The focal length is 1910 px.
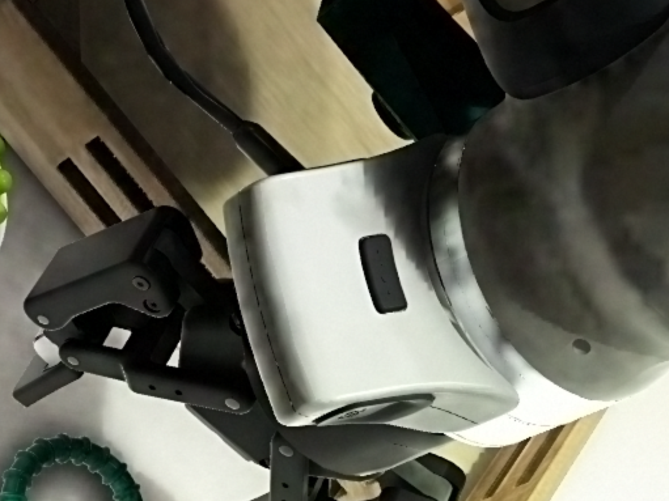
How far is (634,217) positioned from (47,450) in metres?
0.305

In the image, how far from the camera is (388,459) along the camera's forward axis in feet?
1.880

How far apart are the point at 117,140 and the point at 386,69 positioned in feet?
0.550

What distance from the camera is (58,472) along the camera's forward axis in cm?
70.8

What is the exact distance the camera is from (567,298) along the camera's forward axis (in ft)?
1.593

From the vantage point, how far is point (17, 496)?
0.678m

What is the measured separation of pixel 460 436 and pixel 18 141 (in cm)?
28.0

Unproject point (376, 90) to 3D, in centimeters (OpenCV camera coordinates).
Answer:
(1.3, -4.9, 58.6)

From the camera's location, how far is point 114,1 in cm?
81.1

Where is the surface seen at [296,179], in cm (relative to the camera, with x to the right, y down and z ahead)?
(-1.0, -1.8, 49.9)

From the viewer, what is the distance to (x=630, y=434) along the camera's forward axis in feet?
3.059

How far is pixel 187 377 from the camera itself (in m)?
0.603

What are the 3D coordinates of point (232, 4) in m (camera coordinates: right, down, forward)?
(-0.046, -0.110, 0.857)

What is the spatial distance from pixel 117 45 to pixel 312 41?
11.4 cm

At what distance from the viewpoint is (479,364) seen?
0.504 metres

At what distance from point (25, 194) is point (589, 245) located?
331mm

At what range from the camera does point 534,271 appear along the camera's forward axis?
1.598 feet

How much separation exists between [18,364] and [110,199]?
0.074 meters
